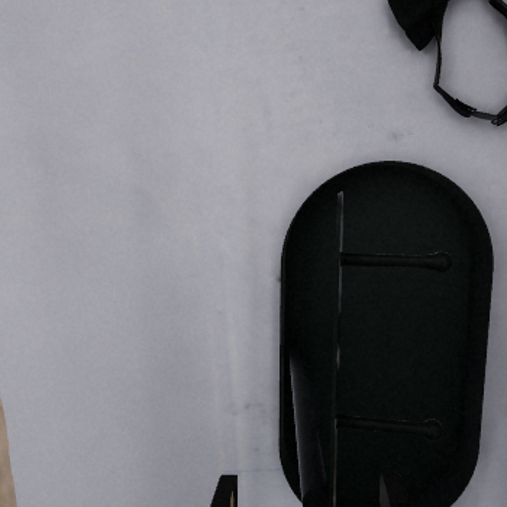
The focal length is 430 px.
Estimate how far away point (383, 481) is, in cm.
17.9
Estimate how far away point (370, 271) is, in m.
0.35
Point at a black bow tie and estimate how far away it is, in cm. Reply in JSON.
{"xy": [426, 12], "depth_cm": 31.4}
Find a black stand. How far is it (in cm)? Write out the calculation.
Location: (362, 390)
Opposite edges: (279, 364), (484, 378)
Size in the image = √((484 − 279)² + (378 − 364)²) = 205 px
Real size ≈ 16.3 cm
Depth = focal length × real size / size in the image = 430 × 16.3 / 205 = 34.2 cm
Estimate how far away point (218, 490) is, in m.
0.18
